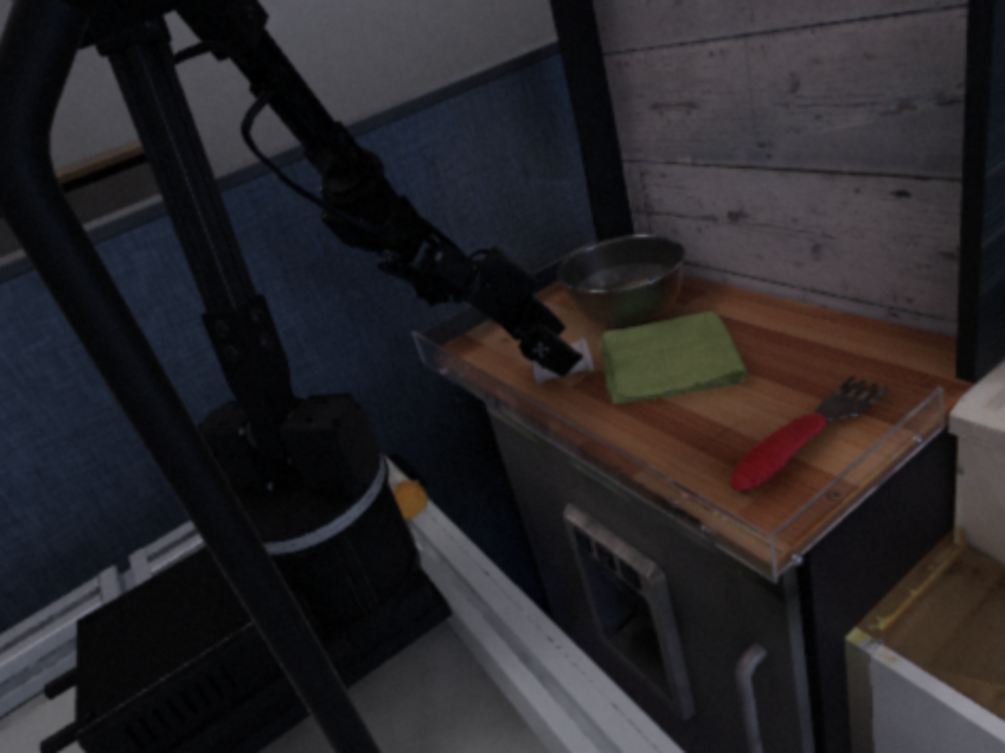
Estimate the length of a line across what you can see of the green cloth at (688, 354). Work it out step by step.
Real size ≈ 10.5 cm
Edges: (603, 371), (735, 345)
Size in pixels = √((735 - 603)² + (371 - 345)²) = 135 px
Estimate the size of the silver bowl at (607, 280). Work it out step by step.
Real size ≈ 11.7 cm
Edges: (559, 280), (680, 280)
Size in pixels = 680 - 559 = 121 px
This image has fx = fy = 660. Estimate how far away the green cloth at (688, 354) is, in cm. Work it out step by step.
Depth = focal length · real size / size in pixels = 660 · 10.5 / 135 = 51.3 cm
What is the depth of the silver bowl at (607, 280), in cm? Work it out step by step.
Depth = focal length · real size / size in pixels = 660 · 11.7 / 121 = 63.8 cm
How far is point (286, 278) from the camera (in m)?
0.671
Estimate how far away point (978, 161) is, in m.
0.371
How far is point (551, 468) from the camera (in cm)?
61.3
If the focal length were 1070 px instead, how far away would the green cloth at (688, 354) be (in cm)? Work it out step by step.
Depth = focal length · real size / size in pixels = 1070 · 10.5 / 135 = 83.2 cm
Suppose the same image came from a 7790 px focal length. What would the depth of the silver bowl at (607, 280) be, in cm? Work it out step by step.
Depth = focal length · real size / size in pixels = 7790 · 11.7 / 121 = 753.2 cm
